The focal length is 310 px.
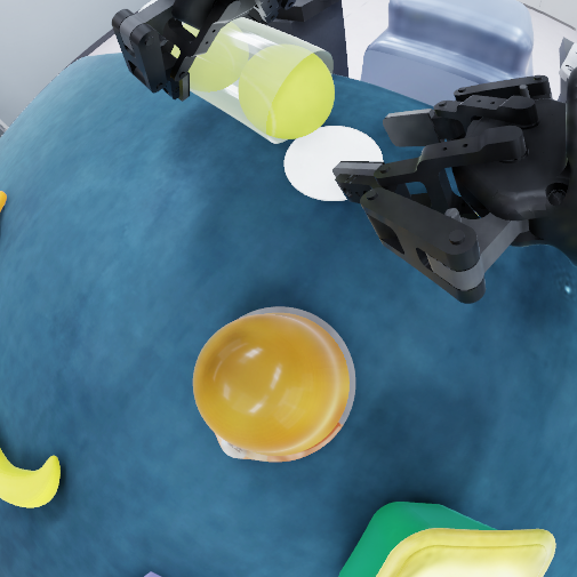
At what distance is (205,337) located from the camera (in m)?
0.184

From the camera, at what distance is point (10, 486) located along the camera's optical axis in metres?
0.132

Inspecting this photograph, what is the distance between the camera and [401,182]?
0.120 meters

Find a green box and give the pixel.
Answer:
(441,552)

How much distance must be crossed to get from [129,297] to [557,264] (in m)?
0.304

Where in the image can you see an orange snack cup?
(291, 387)

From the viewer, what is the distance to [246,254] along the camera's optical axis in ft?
0.649

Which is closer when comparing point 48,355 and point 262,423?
point 262,423

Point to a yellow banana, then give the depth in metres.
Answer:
(3, 479), 0.135 metres

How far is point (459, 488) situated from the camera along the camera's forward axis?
13.1 centimetres

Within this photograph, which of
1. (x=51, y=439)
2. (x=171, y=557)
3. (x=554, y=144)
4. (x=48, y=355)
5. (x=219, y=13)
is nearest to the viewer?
(x=554, y=144)

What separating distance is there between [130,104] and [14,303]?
267 millimetres

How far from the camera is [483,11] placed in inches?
9.36

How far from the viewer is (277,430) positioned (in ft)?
0.370

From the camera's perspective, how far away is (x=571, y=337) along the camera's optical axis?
0.464 feet

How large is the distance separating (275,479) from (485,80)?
49.7cm

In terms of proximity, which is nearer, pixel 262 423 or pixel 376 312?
pixel 262 423

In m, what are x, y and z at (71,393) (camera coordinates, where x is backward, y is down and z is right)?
(-0.185, 0.084, -0.161)

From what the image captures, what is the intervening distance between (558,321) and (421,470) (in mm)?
125

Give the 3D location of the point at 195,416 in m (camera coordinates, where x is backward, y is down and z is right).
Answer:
(-0.169, 0.077, -0.053)
